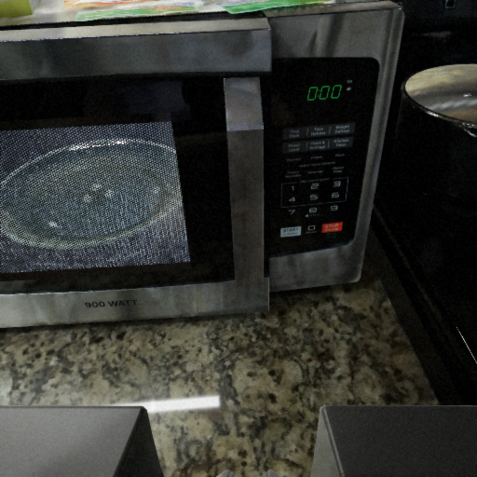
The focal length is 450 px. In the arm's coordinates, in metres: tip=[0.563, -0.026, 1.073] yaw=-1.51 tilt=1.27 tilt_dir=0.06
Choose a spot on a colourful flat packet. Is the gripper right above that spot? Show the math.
Colourful flat packet: at (80, 17)
Going straight down, the gripper lands: below the image
Error right in the image ~ -0.119 m
Error up in the image ~ 0.285 m
Image right, in the arm's axes = (cos(yaw), sin(yaw)) = (cos(-1.51), sin(-1.51)) = (0.061, -0.998)
Image up, in the arm's axes = (-sin(yaw), cos(yaw)) = (0.998, 0.061)
Move = error right * image right + error up * image up = -0.119 * (0.061, -0.998) + 0.285 * (0.998, 0.061) = (0.277, 0.136) m
Target = tip + move = (0.563, -0.026) + (0.277, 0.136) = (0.840, 0.110) m
Distance to move = sqrt(0.277**2 + 0.136**2) = 0.309 m
Lined up (within 0.02 m)? 0.309 >= 0.02, so no
